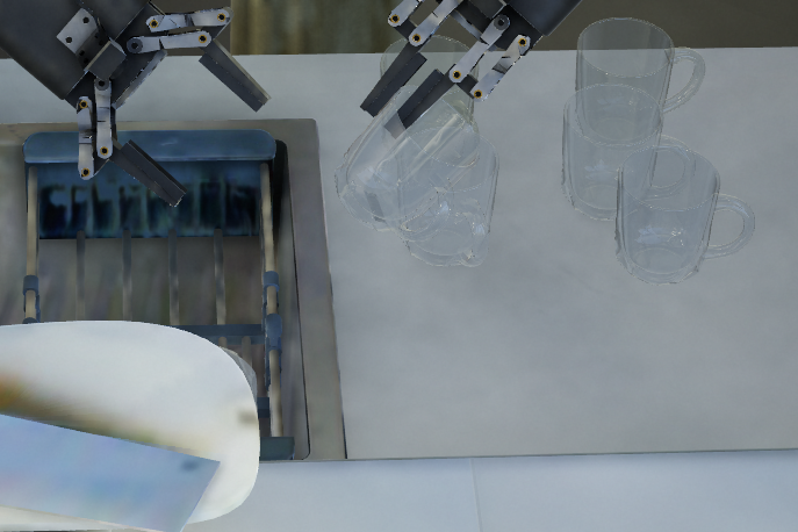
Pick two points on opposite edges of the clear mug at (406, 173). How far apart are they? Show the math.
Real size ≈ 10.5 cm
Endpoints: (366, 226), (456, 110)
Size in the image = √((456 − 366)² + (226 − 110)²) = 147 px
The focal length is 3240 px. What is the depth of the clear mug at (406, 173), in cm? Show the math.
Depth = focal length × real size ÷ size in the image = 3240 × 10.5 ÷ 147 = 231.4 cm
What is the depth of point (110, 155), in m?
2.24
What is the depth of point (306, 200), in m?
2.47
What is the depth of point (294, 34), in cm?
279.2
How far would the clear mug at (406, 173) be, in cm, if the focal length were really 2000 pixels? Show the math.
Depth = focal length × real size ÷ size in the image = 2000 × 10.5 ÷ 147 = 142.9 cm
